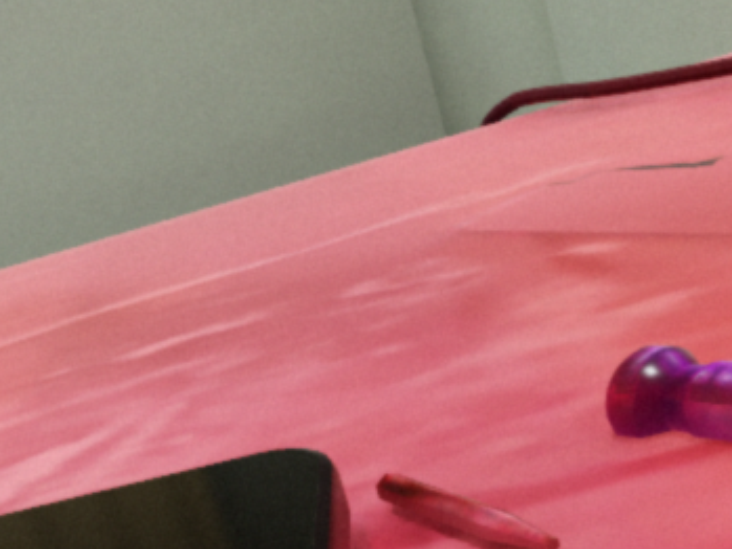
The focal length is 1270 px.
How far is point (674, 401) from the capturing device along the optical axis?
0.148m

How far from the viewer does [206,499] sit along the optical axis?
13.8cm

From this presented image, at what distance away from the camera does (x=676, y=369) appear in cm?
15.1

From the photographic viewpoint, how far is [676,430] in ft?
0.493

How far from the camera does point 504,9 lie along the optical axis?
152.6cm

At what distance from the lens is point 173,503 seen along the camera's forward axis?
0.139 meters

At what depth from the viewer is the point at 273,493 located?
13.5 cm
